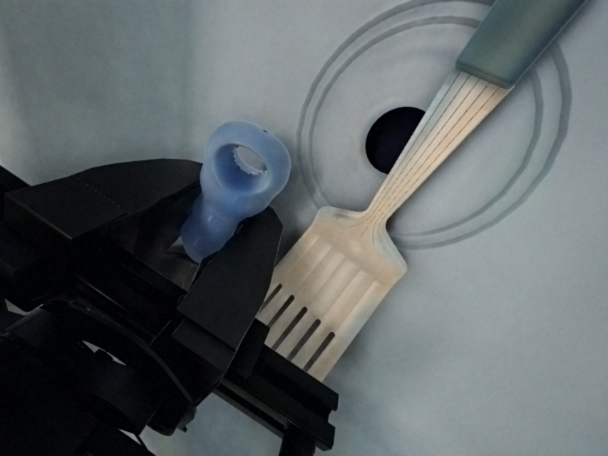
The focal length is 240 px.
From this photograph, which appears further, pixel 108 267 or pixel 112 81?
pixel 112 81

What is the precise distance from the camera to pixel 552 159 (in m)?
0.06

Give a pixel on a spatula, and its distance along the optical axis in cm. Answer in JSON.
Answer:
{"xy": [336, 294], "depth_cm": 8.3}

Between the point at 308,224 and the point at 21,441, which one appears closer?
the point at 21,441

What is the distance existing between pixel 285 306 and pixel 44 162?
0.10 meters

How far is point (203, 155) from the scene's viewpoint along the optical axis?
105mm

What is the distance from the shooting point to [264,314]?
0.09 m

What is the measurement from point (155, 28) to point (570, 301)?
137 mm

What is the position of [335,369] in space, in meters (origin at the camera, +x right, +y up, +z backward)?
(0.012, -0.059, -0.102)

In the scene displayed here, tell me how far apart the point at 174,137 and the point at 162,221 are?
5.5 cm

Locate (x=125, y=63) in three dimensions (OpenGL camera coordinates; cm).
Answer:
(-5.8, 5.3, -7.3)

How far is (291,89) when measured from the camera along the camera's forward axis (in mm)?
79

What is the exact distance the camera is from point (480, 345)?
0.07 metres

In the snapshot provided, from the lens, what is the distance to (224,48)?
0.283ft

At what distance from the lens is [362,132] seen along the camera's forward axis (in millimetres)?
76

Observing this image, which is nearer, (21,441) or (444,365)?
(21,441)

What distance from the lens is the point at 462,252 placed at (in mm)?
68

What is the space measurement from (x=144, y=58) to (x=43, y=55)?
2.6 centimetres
